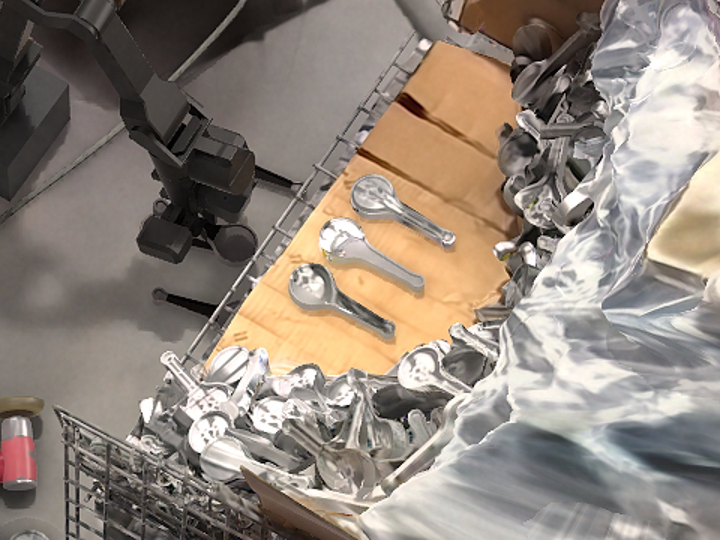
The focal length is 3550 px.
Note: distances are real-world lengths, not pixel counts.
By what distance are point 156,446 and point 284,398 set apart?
17.9 centimetres

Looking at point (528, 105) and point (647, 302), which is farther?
point (528, 105)

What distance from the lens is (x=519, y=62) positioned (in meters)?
4.40

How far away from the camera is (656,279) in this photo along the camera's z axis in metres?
3.70

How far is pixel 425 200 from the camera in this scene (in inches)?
171.79

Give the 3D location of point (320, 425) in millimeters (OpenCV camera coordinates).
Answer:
(-43, 168, 3847)

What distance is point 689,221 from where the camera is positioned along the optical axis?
12.224 feet

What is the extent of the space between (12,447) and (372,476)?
0.67 m

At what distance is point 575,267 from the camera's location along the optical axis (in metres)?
3.82

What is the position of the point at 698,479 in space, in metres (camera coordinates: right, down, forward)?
(0.345, 0.213, 3.619)

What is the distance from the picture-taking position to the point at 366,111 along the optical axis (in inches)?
174.24

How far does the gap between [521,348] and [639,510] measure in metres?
0.24

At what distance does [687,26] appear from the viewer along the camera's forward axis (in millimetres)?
3964

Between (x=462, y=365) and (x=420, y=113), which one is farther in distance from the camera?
(x=420, y=113)

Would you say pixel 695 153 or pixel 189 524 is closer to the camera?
pixel 695 153

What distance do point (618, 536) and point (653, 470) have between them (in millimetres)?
76

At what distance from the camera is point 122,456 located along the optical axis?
3.88 metres
